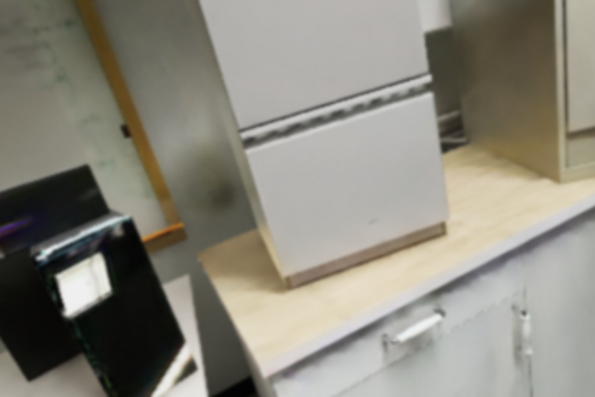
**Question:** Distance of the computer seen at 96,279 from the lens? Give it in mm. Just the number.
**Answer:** 707

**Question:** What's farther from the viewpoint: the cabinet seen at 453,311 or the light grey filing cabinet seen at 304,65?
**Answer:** cabinet

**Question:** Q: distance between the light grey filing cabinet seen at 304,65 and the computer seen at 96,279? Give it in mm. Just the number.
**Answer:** 566

